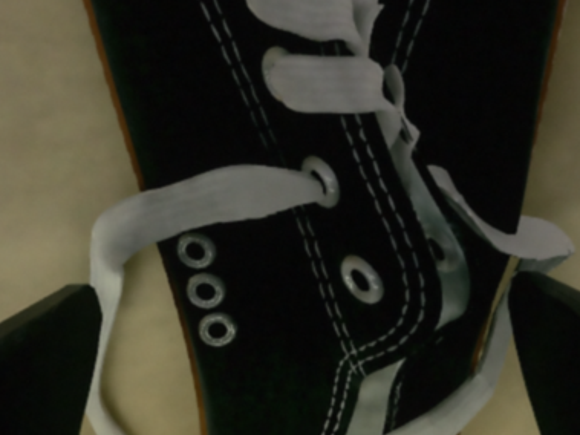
1. Is pixel 45,14 in front of pixel 452,284, as seen from the camera?
no
2. Looking at this photo, what's the depth of the lace near 544,250? Roughly is fine.
13 centimeters
3. How far away from the viewer does pixel 130,337 sit? Roughly is fine.
18 centimeters
4. From this vantage point, how far off is pixel 429,204? Roughly is fine.
11 centimeters
5. How far does the camera sit from pixel 91,339? Roughly is fine.
14 centimeters
6. Estimate the real-world distance between the lace near 544,250 and pixel 130,337. Roughly is fine.
11 centimeters
7. Let me know the depth of pixel 508,325. Roughly is fine.
16 centimeters
8. Give the depth of pixel 337,385 relative to the camera. Roughly is fine.
14 centimeters
